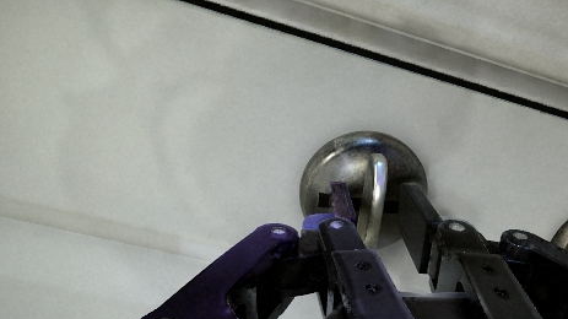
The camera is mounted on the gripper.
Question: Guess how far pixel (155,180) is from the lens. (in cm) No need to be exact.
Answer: Approximately 19 centimetres

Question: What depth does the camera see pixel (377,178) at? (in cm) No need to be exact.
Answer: Approximately 15 centimetres

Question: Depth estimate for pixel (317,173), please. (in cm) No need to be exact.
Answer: Approximately 17 centimetres

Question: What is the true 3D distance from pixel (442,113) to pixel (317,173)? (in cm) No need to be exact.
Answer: Approximately 6 centimetres

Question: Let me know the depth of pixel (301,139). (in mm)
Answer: Approximately 180 millimetres

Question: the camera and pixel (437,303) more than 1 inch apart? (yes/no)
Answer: Yes

